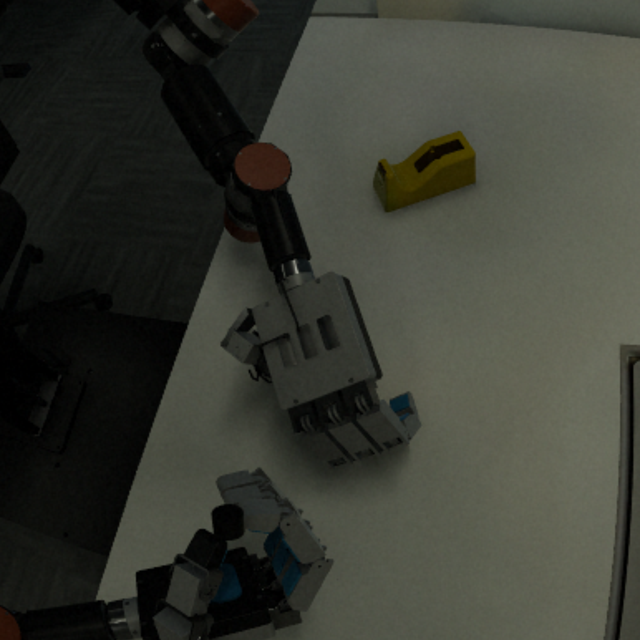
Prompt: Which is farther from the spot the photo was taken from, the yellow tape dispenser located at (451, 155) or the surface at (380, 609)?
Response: The yellow tape dispenser located at (451, 155) sits farther back.

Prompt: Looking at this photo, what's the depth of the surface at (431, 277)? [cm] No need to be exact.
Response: About 80 centimeters from the camera.

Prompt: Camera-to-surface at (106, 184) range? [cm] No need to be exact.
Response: It's about 201 centimeters away.

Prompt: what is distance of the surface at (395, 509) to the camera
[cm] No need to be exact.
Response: The surface at (395, 509) sits about 66 centimeters away.

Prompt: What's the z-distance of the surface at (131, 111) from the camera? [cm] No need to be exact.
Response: Approximately 219 centimeters.

